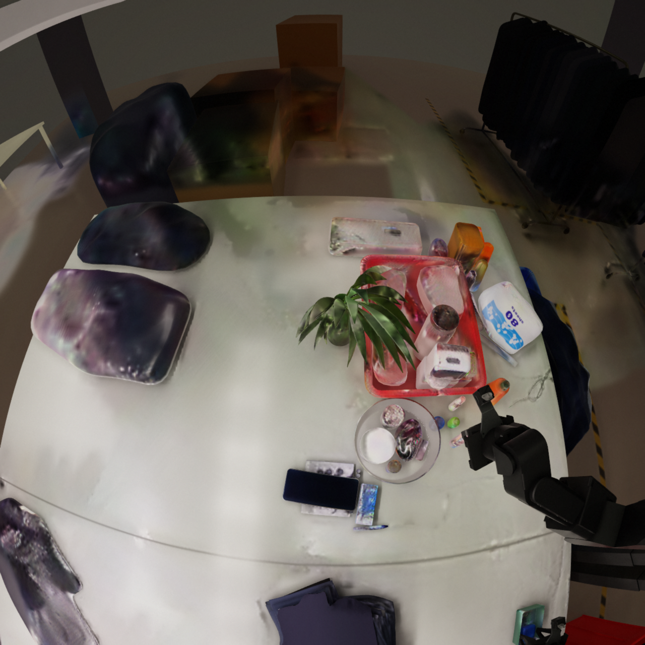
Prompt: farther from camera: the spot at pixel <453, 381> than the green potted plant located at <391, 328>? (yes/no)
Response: yes

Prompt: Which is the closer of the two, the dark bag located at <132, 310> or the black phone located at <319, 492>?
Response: black phone

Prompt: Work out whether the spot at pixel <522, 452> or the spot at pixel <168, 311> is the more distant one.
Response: spot at pixel <168, 311>

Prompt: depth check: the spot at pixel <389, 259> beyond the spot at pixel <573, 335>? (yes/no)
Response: no

